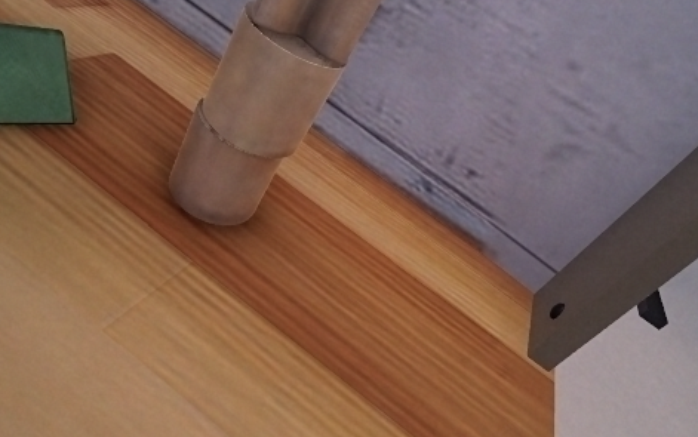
Going straight from the spot at pixel <77, 354> to the plain wooden cylinder at <283, 95> covers 7 centimeters.
Along the optical axis, the spot at pixel <194, 119> is offset behind the spot at pixel <48, 378> by 4 centimeters.
In terms of distance to the camera, between the spot at pixel <70, 125> and the spot at pixel <184, 342> the larger belongs to the spot at pixel <70, 125>.
